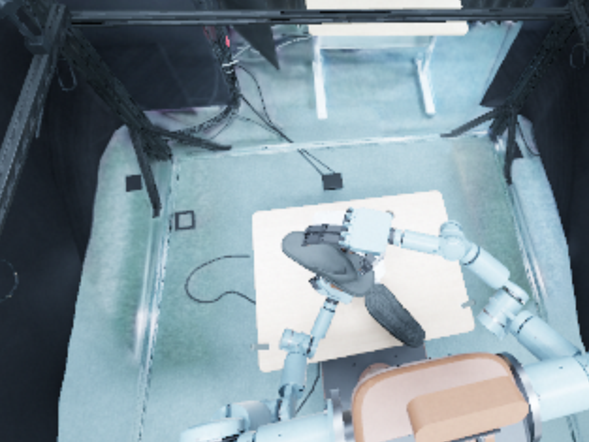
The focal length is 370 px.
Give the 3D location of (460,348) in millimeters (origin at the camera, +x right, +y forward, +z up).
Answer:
(919, 1841, -671)

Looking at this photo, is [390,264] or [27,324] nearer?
[390,264]

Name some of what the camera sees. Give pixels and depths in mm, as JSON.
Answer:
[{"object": "black flip flop", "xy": [397, 328], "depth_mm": 1331}]

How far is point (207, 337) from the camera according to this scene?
6.797 ft

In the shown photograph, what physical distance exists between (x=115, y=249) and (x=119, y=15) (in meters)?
1.202

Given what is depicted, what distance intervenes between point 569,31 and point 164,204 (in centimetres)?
227.2

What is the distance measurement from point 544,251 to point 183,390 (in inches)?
80.84

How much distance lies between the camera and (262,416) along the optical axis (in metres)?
0.866

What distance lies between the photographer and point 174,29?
1951mm

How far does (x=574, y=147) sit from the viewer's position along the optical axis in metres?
1.765

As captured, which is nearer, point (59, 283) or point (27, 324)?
point (27, 324)

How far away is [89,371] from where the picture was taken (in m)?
2.105

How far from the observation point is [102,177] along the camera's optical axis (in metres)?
2.465

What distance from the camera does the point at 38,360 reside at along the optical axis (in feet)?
6.455

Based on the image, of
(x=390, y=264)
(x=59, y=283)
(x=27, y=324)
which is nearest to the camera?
(x=390, y=264)

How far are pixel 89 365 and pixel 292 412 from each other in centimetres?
145.9

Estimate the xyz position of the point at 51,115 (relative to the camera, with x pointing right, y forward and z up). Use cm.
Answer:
(-103.1, 213.5, 51.8)

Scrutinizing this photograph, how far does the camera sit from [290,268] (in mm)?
1517
